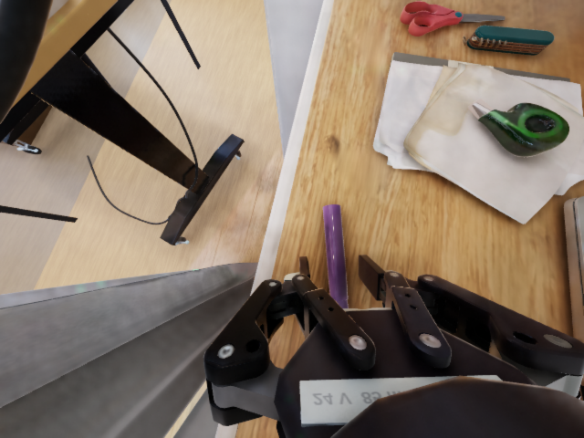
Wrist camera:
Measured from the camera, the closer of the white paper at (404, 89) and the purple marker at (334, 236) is the purple marker.
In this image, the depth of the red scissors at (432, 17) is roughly 23 centimeters.
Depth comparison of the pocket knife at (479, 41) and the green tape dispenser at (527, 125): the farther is the pocket knife.
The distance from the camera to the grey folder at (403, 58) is 23 centimeters.
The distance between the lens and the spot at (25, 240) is 96 centimeters.
